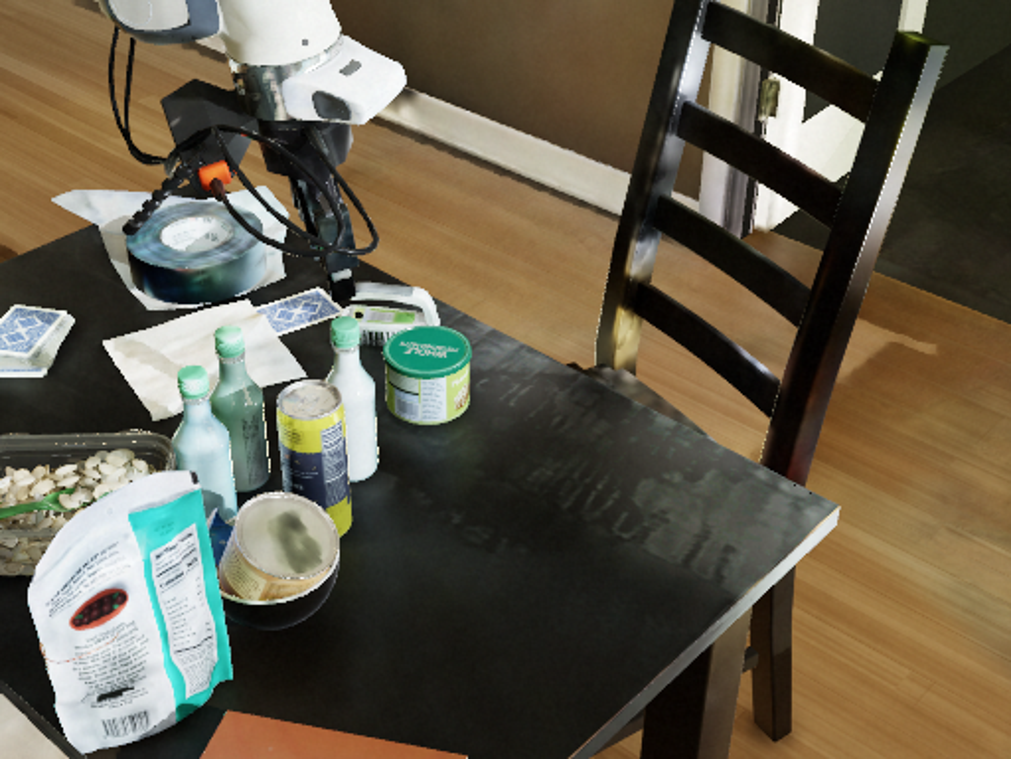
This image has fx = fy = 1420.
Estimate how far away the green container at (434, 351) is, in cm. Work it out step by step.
Actual size ≈ 8.8 cm
Edge pixels: (383, 351), (471, 351)
Size in the image = 471 - 383 = 88 px
Distance = focal length · actual size / size in the image = 1420 · 8.8 / 88 = 142.0 cm
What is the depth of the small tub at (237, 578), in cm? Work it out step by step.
Actual size ≈ 8.3 cm
Edge pixels: (231, 533), (329, 569)
Size in the image = √((329 - 231)² + (569 - 533)²) = 104 px
Distance = focal length · actual size / size in the image = 1420 · 8.3 / 104 = 113.3 cm
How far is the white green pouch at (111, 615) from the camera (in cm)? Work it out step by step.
Actual size ≈ 14.3 cm
Edge pixels: (37, 634), (218, 588)
Size in the image = √((218 - 37)² + (634 - 588)²) = 187 px
Distance = focal length · actual size / size in the image = 1420 · 14.3 / 187 = 108.6 cm
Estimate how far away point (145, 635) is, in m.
1.05
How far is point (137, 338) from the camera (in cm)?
151.9
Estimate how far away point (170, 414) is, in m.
1.41
